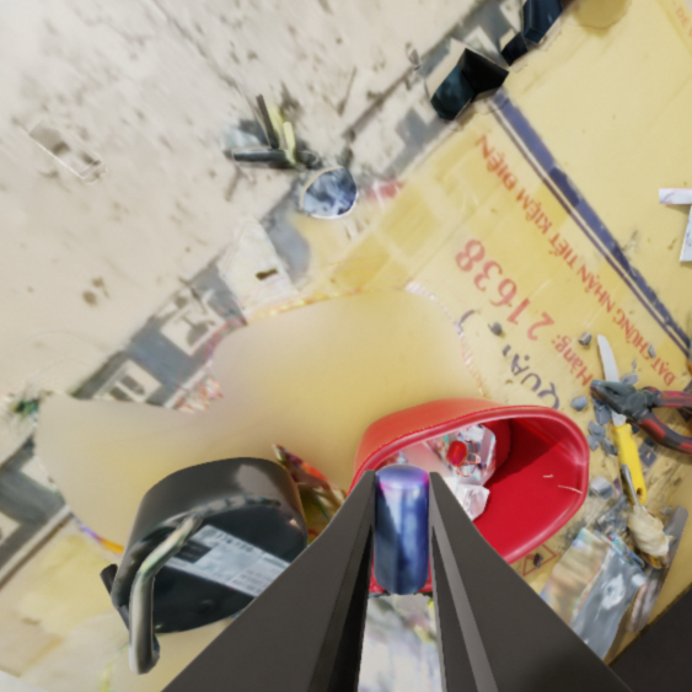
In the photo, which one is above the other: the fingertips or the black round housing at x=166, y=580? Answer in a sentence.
In the photo, the fingertips are above the black round housing at x=166, y=580.

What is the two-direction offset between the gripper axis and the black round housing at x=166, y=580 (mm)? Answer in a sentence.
Lining up the fingers on the black round housing at x=166, y=580 means moving them 146 mm left and 131 mm down.

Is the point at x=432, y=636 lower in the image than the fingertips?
Yes.

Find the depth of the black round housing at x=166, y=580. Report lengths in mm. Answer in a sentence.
In camera coordinates, the black round housing at x=166, y=580 has a depth of 196 mm.

